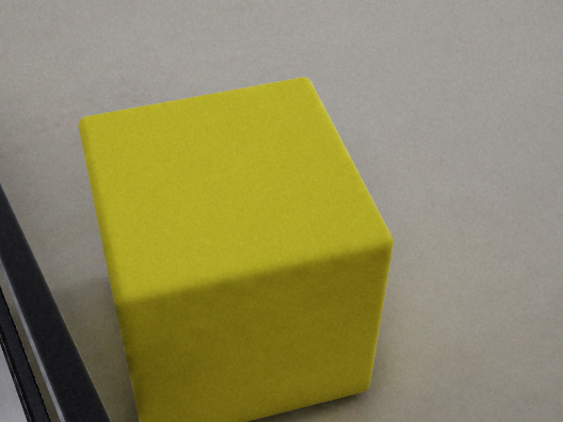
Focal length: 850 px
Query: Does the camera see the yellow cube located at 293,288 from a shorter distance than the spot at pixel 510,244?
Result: Yes
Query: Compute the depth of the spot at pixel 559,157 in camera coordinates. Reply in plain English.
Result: The distance between the lens and the spot at pixel 559,157 is 291 millimetres.
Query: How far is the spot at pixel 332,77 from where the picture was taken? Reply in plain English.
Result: From the viewpoint of this photo, the spot at pixel 332,77 is 320 millimetres away.
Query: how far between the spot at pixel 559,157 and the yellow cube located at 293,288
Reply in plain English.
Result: The segment joining the spot at pixel 559,157 and the yellow cube located at 293,288 has a length of 146 millimetres.
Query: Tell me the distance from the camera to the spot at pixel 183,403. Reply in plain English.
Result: Along the camera's viewing axis, the spot at pixel 183,403 is 203 millimetres out.
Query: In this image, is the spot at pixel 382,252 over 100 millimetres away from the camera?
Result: Yes
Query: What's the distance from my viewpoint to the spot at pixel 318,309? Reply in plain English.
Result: The spot at pixel 318,309 lies at roughly 192 millimetres from the camera.
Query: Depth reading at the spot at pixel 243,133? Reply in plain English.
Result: The spot at pixel 243,133 sits 205 millimetres from the camera.
